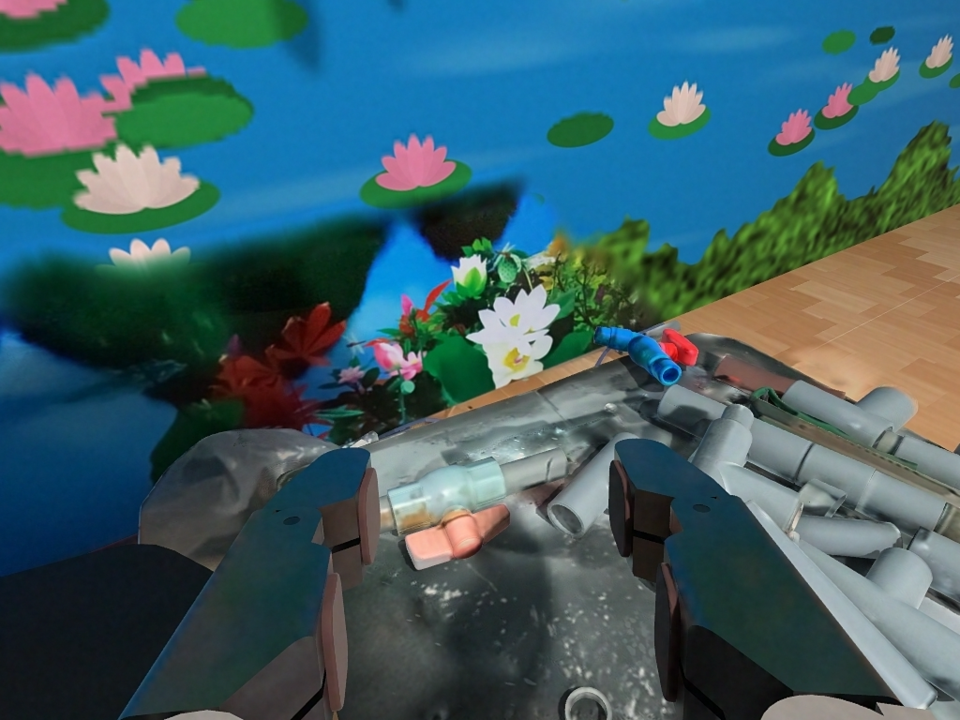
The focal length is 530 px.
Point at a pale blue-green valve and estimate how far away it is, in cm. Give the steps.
Pixel: (410, 503)
Edges: (465, 464), (485, 543)
Size in the image = sqrt((485 - 465)^2 + (543 - 464)^2) = 81 px
Physical size: about 5.2 cm
Distance = focal length * physical size / size in the image = 530 * 5.2 / 81 = 34.0 cm
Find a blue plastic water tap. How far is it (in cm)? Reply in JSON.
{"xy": [622, 339], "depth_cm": 47.5}
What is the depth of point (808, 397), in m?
0.380
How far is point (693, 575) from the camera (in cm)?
12.7
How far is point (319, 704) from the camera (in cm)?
11.9
